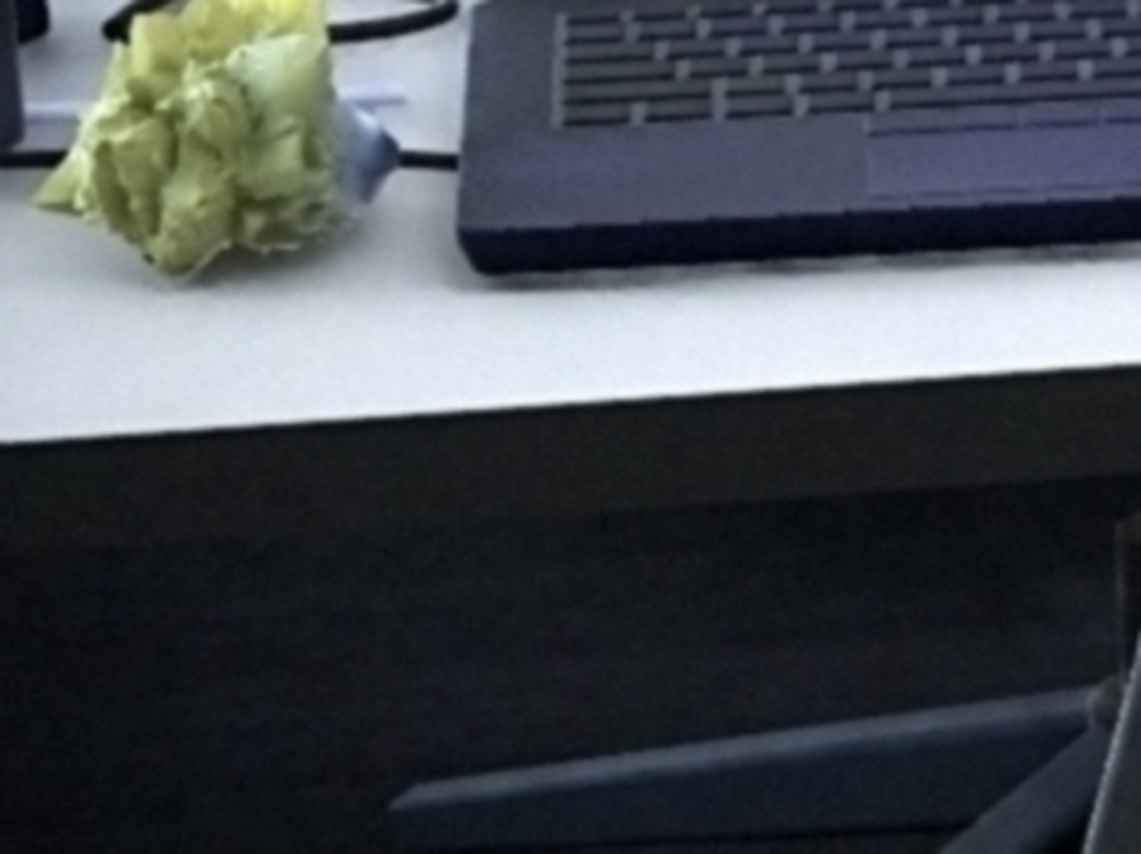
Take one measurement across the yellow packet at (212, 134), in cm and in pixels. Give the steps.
Real span ≈ 7.0 cm
Edge pixels: (140, 14), (281, 248)
Span in pixels = √((281 - 140)² + (248 - 14)²) = 273 px
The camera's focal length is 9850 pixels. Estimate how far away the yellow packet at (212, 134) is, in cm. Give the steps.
Depth = focal length · real span / span in pixels = 9850 · 7.0 / 273 = 252.6 cm
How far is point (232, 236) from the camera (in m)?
2.510
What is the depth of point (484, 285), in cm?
249.9
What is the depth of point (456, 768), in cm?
416.1
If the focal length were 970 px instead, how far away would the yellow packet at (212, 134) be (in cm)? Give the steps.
Depth = focal length · real span / span in pixels = 970 · 7.0 / 273 = 24.9 cm
